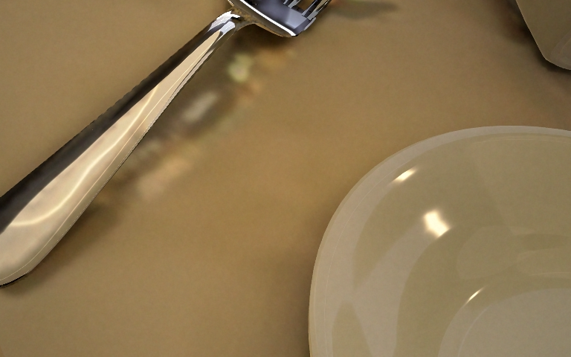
Of the spot at pixel (346, 27) and the spot at pixel (54, 229), which one is farther from the camera? Answer: Farther: the spot at pixel (346, 27)
Not the pixel distance, the real one: how far is the spot at pixel (346, 27) from the silver fork at (68, 181)? Answer: Best guess: 5.3 inches.
Please tell me the depth of the silver fork at (68, 181) as seen from the camera. Answer: 16.1 inches.
Range to the spot at pixel (172, 143)? Answer: Its depth is about 17.5 inches.
I'm wondering how far the spot at pixel (54, 229) is from the spot at pixel (172, 143). Answer: Best guess: 2.2 inches.
